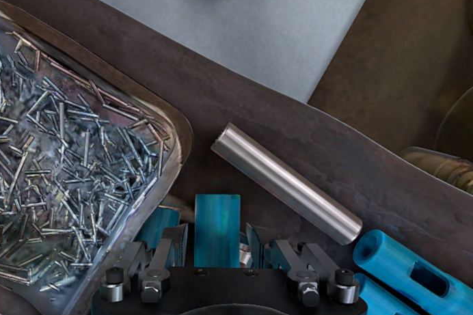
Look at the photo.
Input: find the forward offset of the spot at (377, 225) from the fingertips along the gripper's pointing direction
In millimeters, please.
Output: The approach depth from the fingertips to the spot at (377, 225) is about 10 mm.
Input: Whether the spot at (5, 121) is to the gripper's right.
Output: no
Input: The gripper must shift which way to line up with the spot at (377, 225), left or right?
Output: To center on the spot at (377, 225), the arm must translate right.
